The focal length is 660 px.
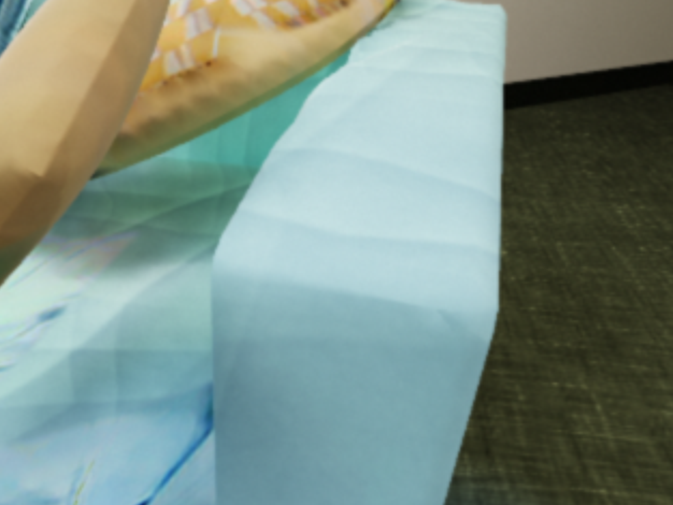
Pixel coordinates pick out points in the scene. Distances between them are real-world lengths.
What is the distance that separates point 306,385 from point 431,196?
138 millimetres

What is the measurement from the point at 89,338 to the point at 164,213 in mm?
306

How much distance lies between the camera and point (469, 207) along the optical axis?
0.40 meters

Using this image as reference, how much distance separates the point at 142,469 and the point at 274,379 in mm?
204

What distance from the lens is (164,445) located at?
51.2cm

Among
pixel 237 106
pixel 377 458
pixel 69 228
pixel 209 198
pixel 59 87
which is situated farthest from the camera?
pixel 209 198

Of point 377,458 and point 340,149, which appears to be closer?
point 377,458

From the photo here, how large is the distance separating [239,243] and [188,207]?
618 mm

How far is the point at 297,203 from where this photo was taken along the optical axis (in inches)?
15.28

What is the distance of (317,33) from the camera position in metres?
0.79

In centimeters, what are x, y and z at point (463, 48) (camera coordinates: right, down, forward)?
(13.3, -21.5, 79.7)

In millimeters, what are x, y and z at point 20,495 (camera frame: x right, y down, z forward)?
(-238, 181, 452)

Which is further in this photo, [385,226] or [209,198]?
[209,198]

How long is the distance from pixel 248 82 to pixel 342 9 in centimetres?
16.2

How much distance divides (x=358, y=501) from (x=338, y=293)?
0.14 meters

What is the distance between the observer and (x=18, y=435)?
505 millimetres

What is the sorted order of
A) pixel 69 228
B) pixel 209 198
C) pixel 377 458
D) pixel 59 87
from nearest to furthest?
pixel 59 87
pixel 377 458
pixel 69 228
pixel 209 198

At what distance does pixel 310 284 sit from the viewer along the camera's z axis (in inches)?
12.90

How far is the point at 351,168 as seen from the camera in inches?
17.45

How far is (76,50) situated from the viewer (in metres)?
0.30

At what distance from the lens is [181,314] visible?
68.9 cm

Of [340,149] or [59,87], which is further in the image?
[340,149]

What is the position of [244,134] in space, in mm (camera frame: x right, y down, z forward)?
(-157, -188, 1126)
